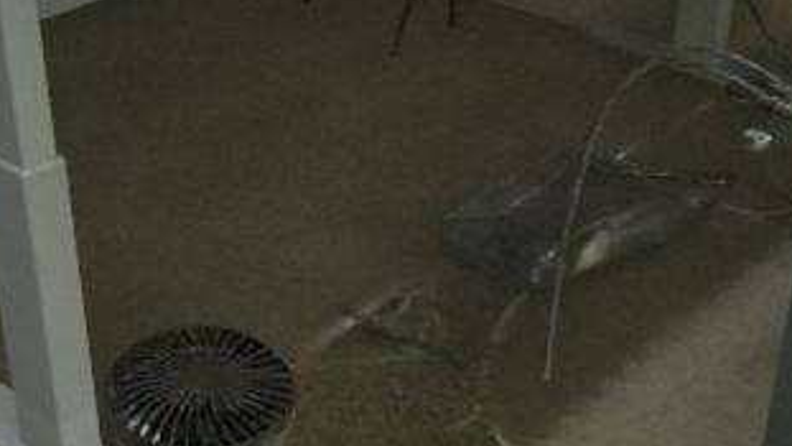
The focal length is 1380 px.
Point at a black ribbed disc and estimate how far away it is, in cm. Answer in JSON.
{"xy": [197, 406], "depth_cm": 145.7}
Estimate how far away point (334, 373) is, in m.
1.65
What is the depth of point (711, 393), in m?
1.62
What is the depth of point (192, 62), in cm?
243.5
